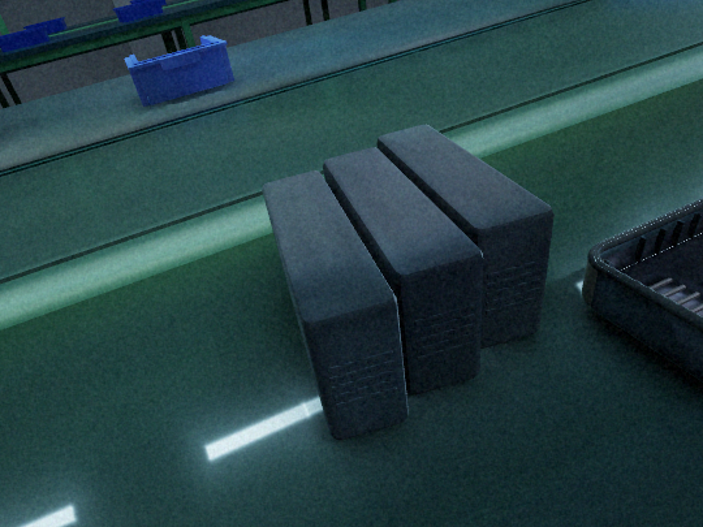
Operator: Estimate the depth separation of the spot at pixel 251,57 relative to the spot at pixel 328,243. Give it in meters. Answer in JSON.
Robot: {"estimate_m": 0.662}
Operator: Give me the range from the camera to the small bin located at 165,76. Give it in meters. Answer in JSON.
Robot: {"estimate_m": 0.631}
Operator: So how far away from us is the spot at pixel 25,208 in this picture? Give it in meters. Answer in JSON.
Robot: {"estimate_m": 0.387}
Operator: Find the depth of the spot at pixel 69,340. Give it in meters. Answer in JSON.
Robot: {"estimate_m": 0.224}
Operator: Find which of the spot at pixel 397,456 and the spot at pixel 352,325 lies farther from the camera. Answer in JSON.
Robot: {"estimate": "spot at pixel 397,456"}
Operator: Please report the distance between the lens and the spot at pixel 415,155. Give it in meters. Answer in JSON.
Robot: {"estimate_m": 0.208}
